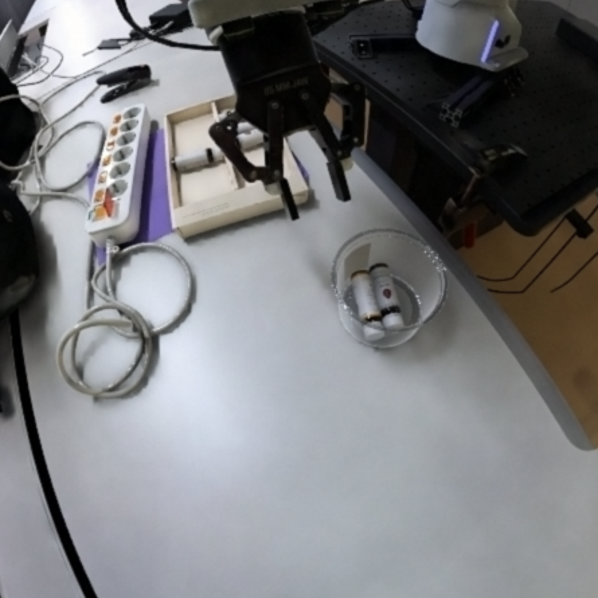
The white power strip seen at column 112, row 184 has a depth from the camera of 498mm.
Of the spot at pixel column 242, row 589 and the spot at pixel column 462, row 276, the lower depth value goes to the spot at pixel column 242, row 589.
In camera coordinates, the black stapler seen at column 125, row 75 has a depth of 657mm.
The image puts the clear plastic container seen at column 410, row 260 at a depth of 406mm.
